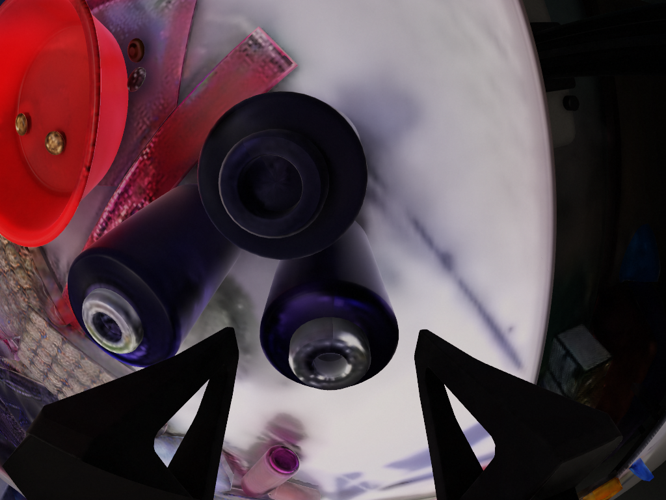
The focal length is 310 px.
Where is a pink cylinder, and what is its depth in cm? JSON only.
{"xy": [265, 481], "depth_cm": 24.1}
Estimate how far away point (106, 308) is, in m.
0.083
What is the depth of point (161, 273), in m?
0.094
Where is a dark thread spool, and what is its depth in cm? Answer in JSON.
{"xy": [269, 205], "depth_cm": 7.7}
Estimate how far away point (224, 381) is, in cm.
9.5
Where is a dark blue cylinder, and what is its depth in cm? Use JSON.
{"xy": [310, 299], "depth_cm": 9.3}
